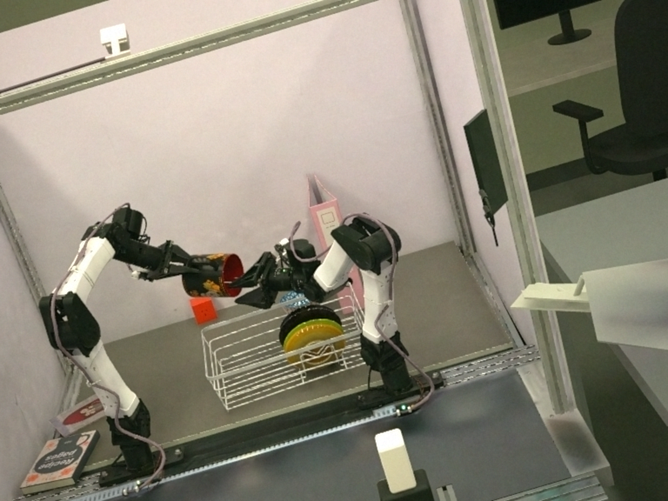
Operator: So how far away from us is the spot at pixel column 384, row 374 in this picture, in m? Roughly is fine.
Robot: 2.6 meters
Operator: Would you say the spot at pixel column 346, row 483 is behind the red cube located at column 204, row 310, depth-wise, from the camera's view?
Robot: no
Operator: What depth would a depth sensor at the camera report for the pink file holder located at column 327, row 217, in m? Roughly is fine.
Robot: 3.0 meters
